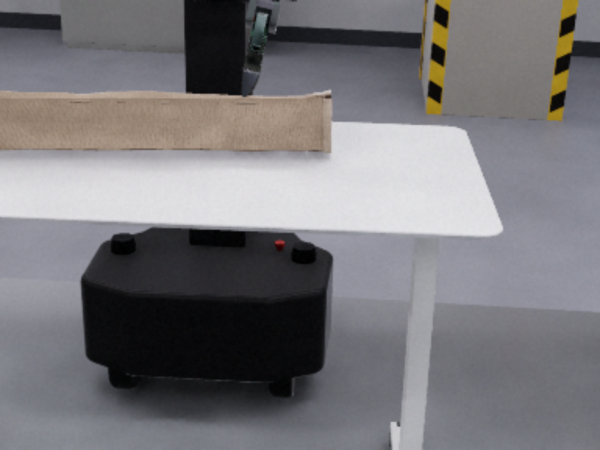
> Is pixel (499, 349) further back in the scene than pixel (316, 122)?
yes
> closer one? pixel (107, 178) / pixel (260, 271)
pixel (107, 178)
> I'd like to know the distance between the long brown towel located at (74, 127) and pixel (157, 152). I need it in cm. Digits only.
15
